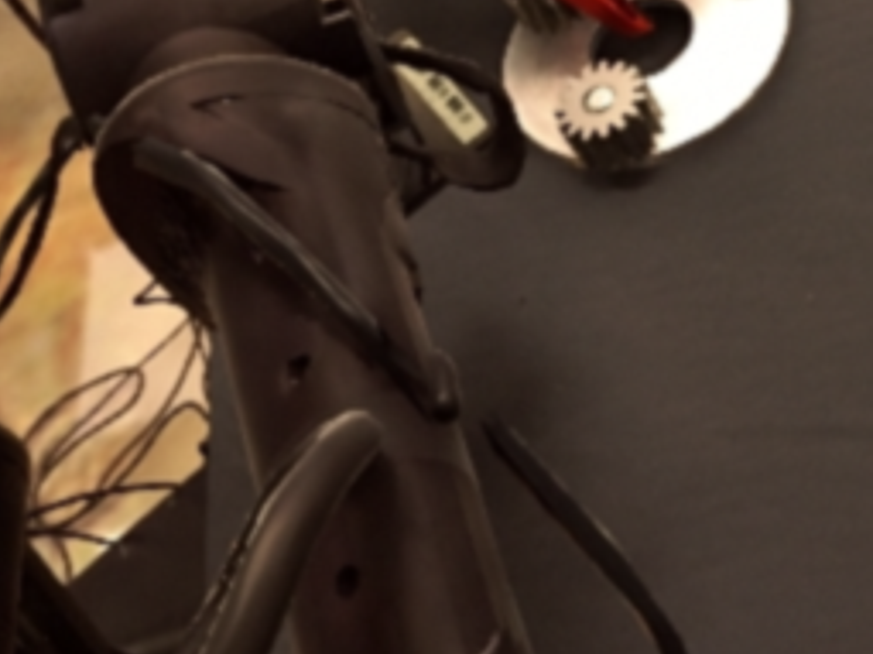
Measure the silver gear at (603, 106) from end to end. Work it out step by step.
Real size ≈ 4.5 cm
Opposite edges: (582, 75), (639, 160)
Size in the image = √((639 − 582)² + (160 − 75)²) = 102 px
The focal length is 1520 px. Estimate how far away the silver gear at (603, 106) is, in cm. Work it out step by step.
Distance from the camera = focal length × real size ÷ size in the image = 1520 × 4.5 ÷ 102 = 67.1 cm
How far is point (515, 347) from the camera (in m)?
0.630
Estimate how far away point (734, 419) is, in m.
0.571
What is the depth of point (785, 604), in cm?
52.1
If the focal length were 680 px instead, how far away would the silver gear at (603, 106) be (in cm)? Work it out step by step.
Distance from the camera = focal length × real size ÷ size in the image = 680 × 4.5 ÷ 102 = 30.0 cm
